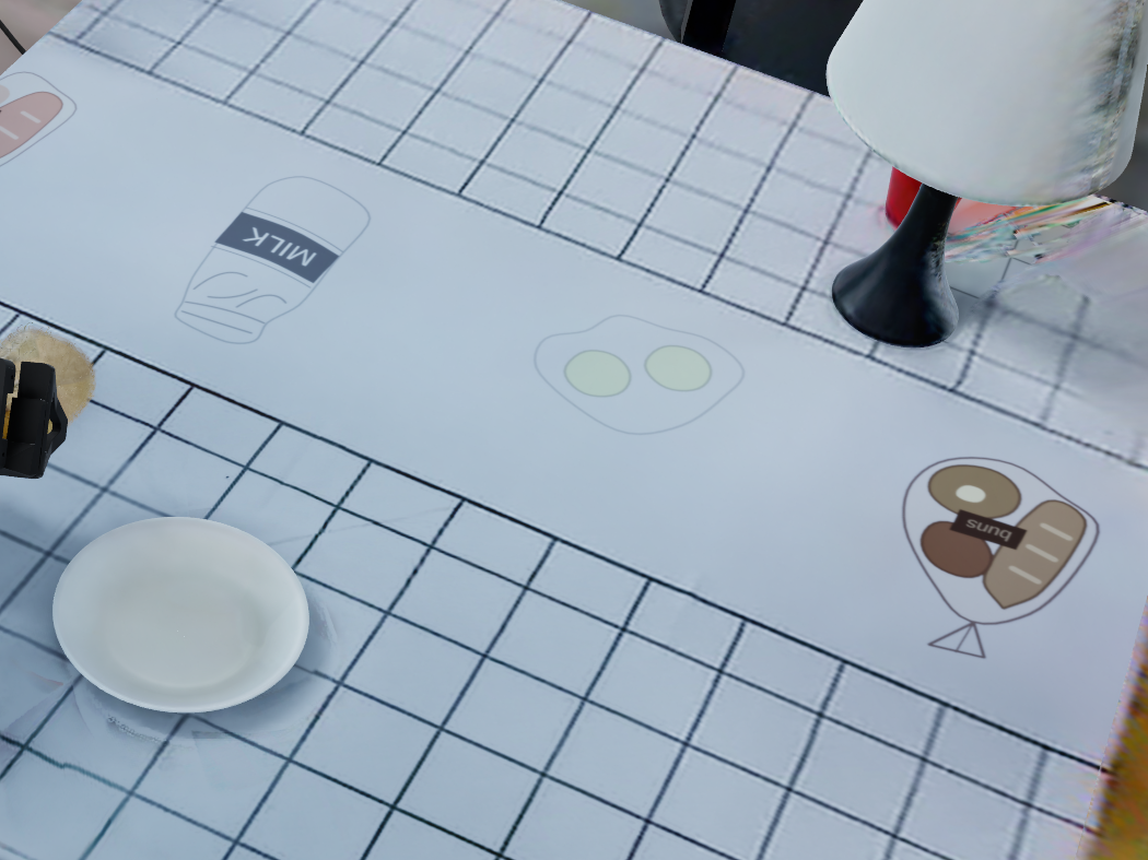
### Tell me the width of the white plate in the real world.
0.16 metres

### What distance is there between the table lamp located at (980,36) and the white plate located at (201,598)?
0.62 metres

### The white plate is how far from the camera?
1.33 metres

